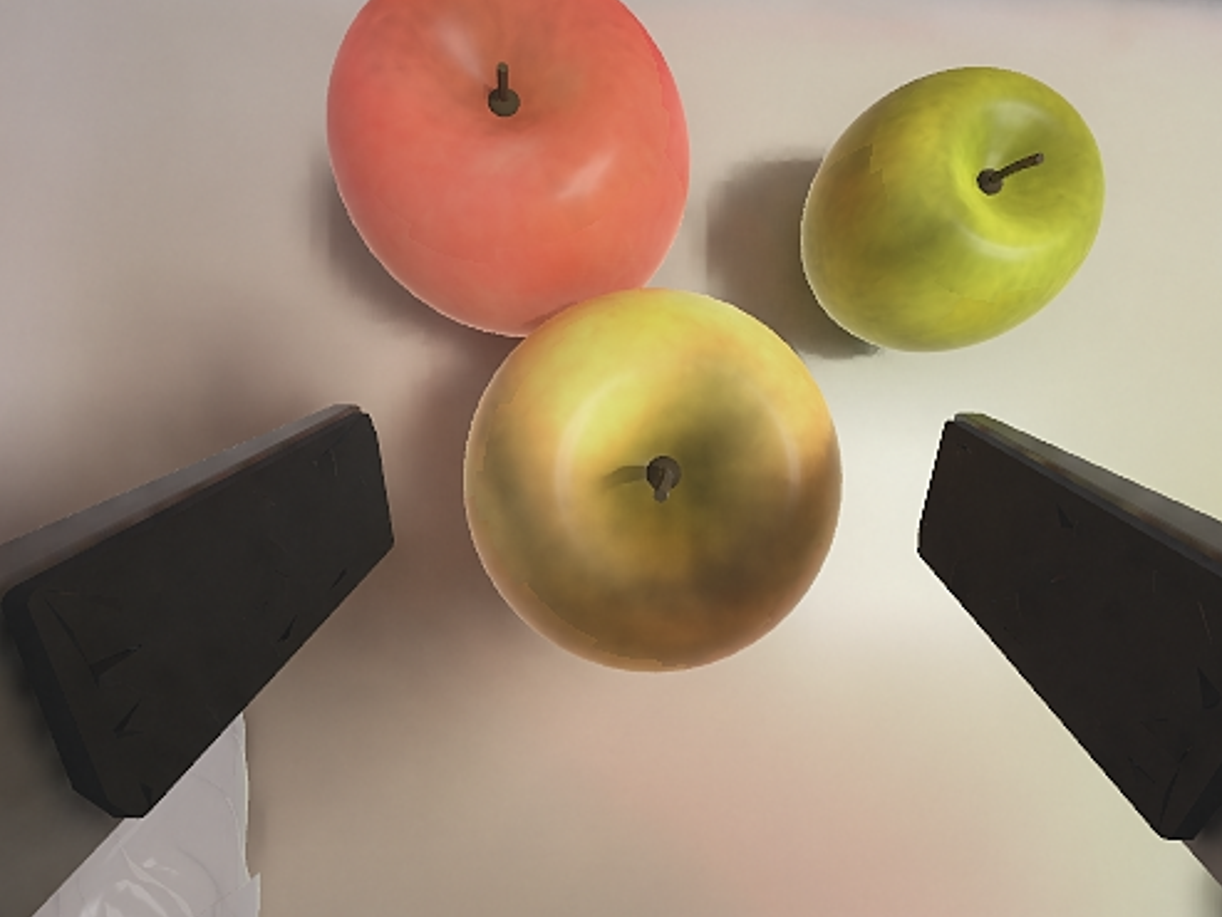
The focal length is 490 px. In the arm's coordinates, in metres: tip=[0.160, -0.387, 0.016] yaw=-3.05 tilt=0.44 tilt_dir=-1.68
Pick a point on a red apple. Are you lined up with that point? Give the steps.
Red apple: at (519, 219)
Spot straight below the gripper: (653, 484)
Error right in the image ~ -0.024 m
Error up in the image ~ 0.045 m
Image right, in the arm's axes = (cos(yaw), sin(yaw)) = (cos(-3.05), sin(-3.05)) = (-0.996, -0.091)
Image up, in the arm's axes = (-sin(yaw), cos(yaw)) = (0.091, -0.996)
Move = error right * image right + error up * image up = -0.024 * (-0.996, -0.091) + 0.045 * (0.091, -0.996) = (0.028, -0.043) m
Goal = tip + move = (0.160, -0.387) + (0.028, -0.043) = (0.188, -0.430) m
Length of the move = sqrt(0.028**2 + (-0.043)**2) = 0.051 m
Lined up (within 0.02 m)? 0.051 >= 0.02, so no
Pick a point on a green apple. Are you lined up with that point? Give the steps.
Green apple: at (950, 152)
Spot straight below the gripper: (653, 484)
Error right in the image ~ 0.060 m
Error up in the image ~ 0.068 m
Image right, in the arm's axes = (cos(yaw), sin(yaw)) = (cos(-3.05), sin(-3.05)) = (-0.996, -0.091)
Image up, in the arm's axes = (-sin(yaw), cos(yaw)) = (0.091, -0.996)
Move = error right * image right + error up * image up = 0.060 * (-0.996, -0.091) + 0.068 * (0.091, -0.996) = (-0.054, -0.073) m
Goal = tip + move = (0.160, -0.387) + (-0.054, -0.073) = (0.106, -0.460) m
Length of the move = sqrt((-0.054)**2 + (-0.073)**2) = 0.091 m
Lined up (within 0.02 m)? 0.091 >= 0.02, so no
